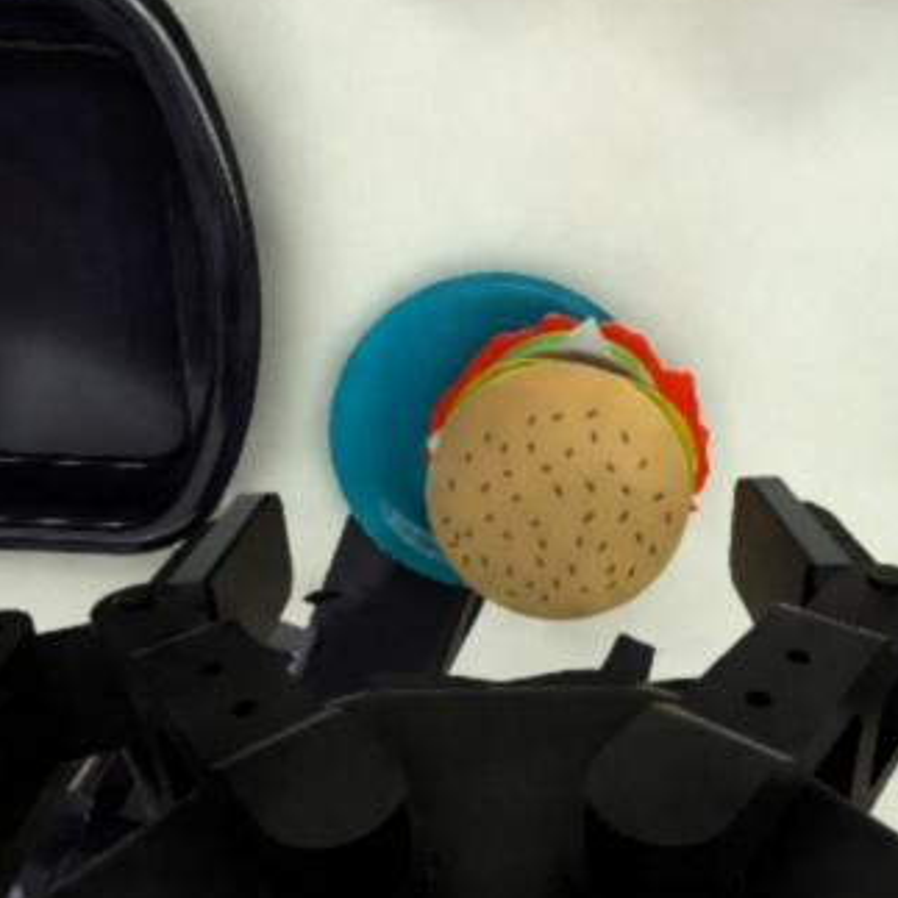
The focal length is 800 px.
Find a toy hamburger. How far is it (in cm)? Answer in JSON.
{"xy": [599, 504], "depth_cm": 18.3}
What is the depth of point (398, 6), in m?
0.208
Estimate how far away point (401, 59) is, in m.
0.213
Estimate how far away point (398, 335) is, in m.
0.231
